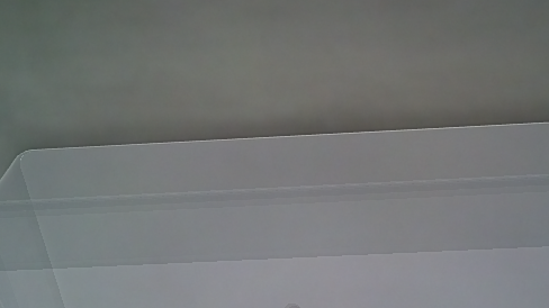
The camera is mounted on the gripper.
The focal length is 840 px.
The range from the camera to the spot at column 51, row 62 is 11.5cm.
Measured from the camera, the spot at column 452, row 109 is 11.4cm away.
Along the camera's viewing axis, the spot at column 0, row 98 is 11.8cm out.
